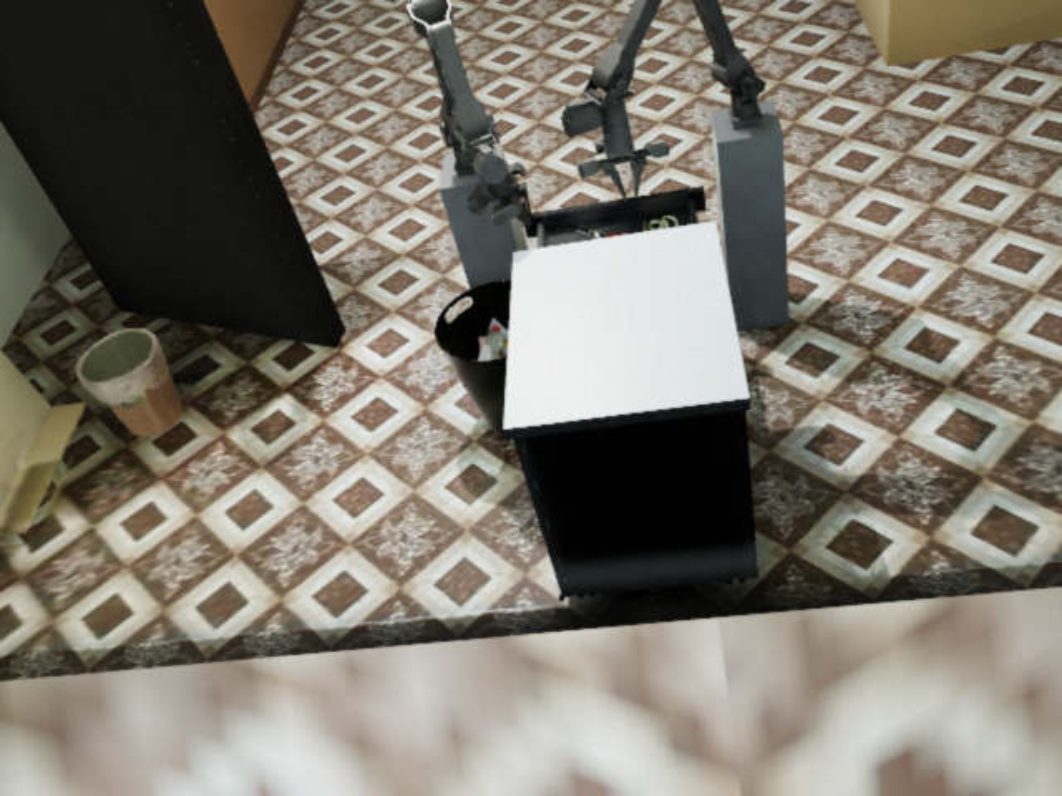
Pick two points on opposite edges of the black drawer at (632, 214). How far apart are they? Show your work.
Actual size ≈ 38.6 cm
Endpoints: (526, 232), (705, 203)
Size in pixels = √((705 − 526)² + (232 − 203)²) = 181 px
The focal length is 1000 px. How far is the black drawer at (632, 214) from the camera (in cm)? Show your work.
Distance from the camera = focal length × actual size ÷ size in pixels = 1000 × 38.6 ÷ 181 = 213.3 cm
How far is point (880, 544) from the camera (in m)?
2.010
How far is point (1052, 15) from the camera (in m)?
3.165
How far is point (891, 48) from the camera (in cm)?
325.2
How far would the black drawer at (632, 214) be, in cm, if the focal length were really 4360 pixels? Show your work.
Distance from the camera = focal length × actual size ÷ size in pixels = 4360 × 38.6 ÷ 181 = 929.8 cm
